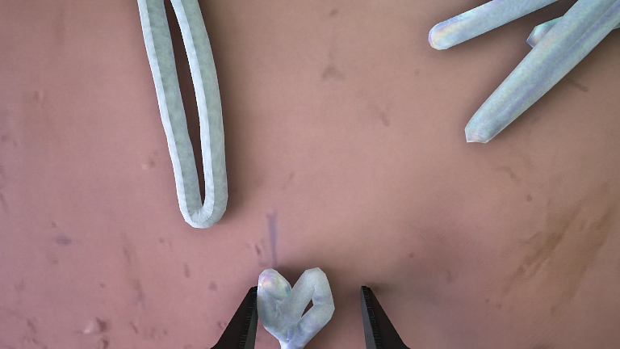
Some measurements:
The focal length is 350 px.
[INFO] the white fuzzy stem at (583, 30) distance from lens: 9.7 cm
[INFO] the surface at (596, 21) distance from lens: 9.6 cm
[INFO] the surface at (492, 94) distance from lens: 11.0 cm
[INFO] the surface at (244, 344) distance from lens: 9.9 cm
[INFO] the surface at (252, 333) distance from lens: 11.1 cm
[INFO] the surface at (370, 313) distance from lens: 11.1 cm
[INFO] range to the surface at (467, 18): 9.6 cm
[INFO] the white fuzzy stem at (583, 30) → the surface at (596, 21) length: 0.4 cm
